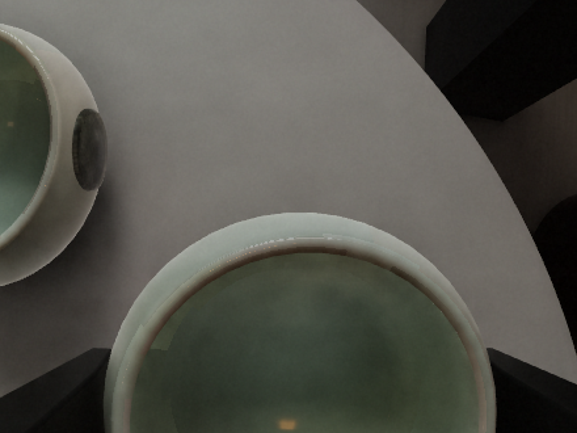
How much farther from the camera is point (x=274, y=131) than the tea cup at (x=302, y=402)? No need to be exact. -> about 2 in
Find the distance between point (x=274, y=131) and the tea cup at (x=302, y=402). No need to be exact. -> about 3 in
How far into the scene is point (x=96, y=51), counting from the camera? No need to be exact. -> about 6 in
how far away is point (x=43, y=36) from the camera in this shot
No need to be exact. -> about 6 in
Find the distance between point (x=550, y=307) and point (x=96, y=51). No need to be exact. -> about 6 in
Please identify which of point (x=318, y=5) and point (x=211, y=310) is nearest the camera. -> point (x=211, y=310)
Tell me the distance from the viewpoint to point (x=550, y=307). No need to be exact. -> about 7 in
